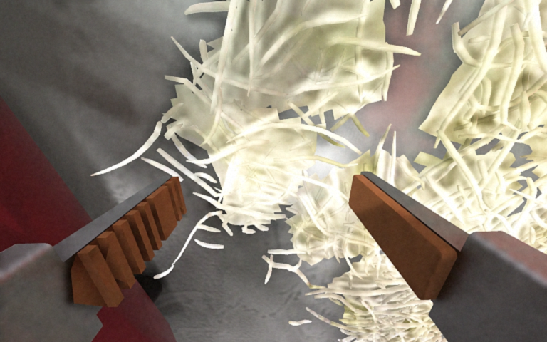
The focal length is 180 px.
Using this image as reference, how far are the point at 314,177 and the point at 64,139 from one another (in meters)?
0.15

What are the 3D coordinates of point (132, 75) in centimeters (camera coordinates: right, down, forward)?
(-7.5, -5.1, 9.4)

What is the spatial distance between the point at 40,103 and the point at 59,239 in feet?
0.25

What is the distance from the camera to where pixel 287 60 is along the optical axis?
86 millimetres

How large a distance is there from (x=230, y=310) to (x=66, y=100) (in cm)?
20.2

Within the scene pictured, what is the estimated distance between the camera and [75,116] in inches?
3.97

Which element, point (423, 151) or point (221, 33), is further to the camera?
point (423, 151)

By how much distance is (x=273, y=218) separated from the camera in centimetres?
11.9

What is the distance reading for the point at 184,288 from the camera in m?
0.16

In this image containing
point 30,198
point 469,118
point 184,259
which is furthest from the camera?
point 184,259

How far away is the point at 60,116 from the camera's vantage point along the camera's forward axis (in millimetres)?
101

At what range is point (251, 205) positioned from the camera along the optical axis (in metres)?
0.12

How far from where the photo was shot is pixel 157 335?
12.4cm

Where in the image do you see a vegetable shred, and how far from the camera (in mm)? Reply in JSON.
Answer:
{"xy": [172, 172], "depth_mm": 112}

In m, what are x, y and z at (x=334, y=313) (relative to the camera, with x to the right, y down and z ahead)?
(0.061, 0.144, 0.177)

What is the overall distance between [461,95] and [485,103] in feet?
0.05

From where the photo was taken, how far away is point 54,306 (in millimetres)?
31
